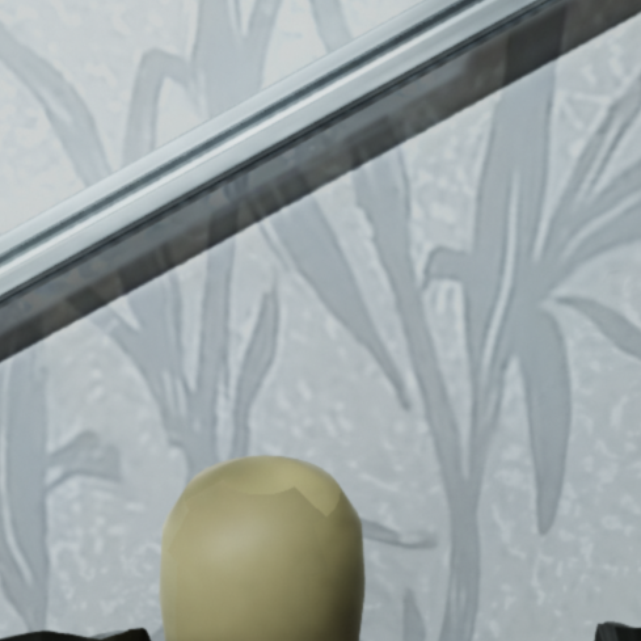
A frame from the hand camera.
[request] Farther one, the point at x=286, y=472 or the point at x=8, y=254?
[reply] The point at x=8, y=254 lies farther out.
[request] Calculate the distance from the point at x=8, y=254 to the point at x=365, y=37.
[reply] Around 228 mm, point to point.
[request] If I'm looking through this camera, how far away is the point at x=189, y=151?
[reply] Somewhere near 473 mm.
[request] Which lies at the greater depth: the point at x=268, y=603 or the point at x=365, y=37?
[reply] The farther one is the point at x=365, y=37.
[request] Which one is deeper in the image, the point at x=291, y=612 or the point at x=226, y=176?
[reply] That would be the point at x=226, y=176.
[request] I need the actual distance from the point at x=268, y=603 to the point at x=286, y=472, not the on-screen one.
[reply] Looks like 14 mm.
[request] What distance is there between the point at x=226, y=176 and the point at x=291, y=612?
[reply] Approximately 413 mm.
